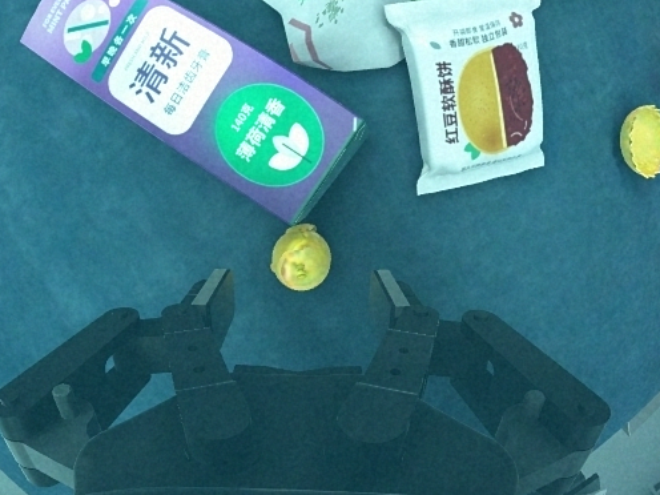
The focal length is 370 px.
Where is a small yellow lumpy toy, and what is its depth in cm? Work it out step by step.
Position in the image: (304, 262)
Opposite edges: (285, 234), (317, 285)
Apparent span = sqrt((317 - 285)^2 + (285 - 234)^2) = 60 px
True span: about 3.0 cm
Distance from the camera = focal length * true span / apparent span = 370 * 3.0 / 60 = 18.5 cm
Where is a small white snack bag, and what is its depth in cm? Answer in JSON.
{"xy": [491, 103], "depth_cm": 15.9}
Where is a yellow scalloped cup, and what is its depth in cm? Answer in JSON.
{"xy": [639, 128], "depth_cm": 17.9}
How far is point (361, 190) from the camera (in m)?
0.197
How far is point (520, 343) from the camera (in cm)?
8.2
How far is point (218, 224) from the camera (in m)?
0.202
